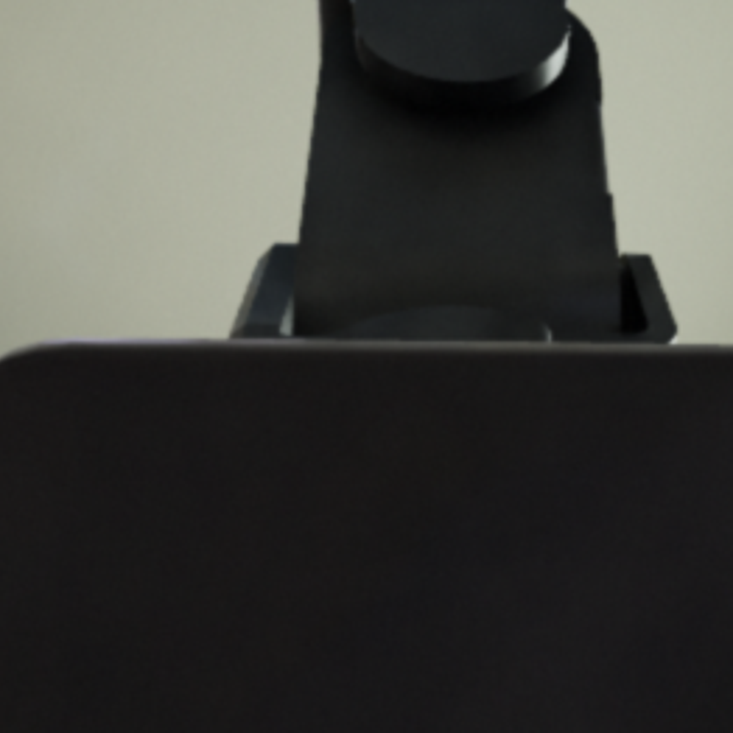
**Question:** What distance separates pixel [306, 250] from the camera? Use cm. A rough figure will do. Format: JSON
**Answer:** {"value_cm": 24}

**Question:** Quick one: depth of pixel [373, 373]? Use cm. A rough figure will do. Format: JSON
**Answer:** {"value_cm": 8}

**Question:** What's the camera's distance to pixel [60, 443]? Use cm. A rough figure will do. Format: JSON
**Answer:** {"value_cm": 9}

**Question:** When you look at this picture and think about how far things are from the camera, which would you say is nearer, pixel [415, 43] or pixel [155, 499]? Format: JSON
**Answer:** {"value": "pixel [155, 499]"}

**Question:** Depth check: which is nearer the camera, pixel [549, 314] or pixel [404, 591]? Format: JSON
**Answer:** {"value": "pixel [404, 591]"}

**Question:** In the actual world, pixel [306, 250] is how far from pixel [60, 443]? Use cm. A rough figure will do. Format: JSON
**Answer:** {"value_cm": 15}

